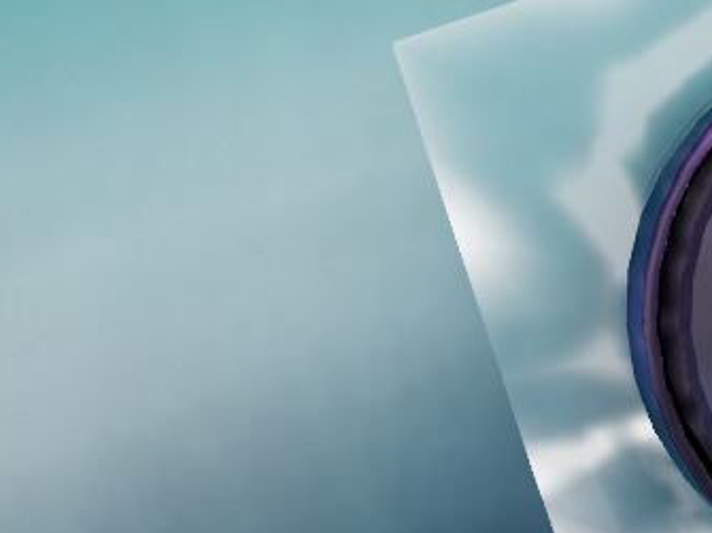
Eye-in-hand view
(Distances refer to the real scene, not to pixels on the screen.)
how far is it pixel x=1, y=260 to pixel x=383, y=238
4 cm

What's the depth of pixel x=383, y=238 in this frame?
18 cm

Estimate the camera's range to pixel x=211, y=130.
18 cm

